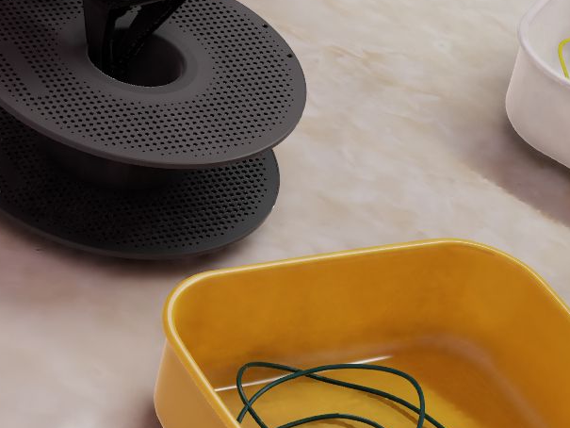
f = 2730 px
the dark green cable at (333, 416) camera depth = 1.5 m
point (275, 226) to point (378, 347) straight line = 0.1 m
deeper object, point (101, 395) vs point (289, 139) = point (289, 139)
depth at point (383, 379) = 1.5 m
